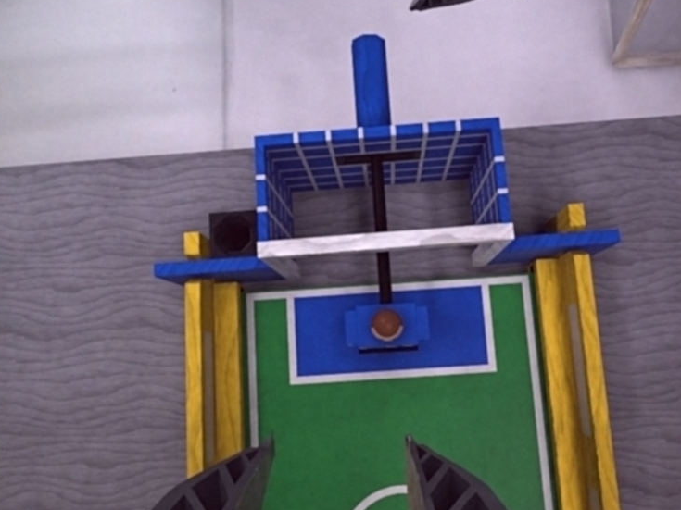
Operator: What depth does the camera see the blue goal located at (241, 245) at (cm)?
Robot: 29.3 cm.
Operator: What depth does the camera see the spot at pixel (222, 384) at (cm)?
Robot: 26.9 cm.
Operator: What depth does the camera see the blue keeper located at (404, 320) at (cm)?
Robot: 23.6 cm.
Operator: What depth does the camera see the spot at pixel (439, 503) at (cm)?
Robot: 14.2 cm.
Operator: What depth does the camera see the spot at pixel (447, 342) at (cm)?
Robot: 27.3 cm.
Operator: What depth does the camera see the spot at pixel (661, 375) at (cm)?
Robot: 27.3 cm.
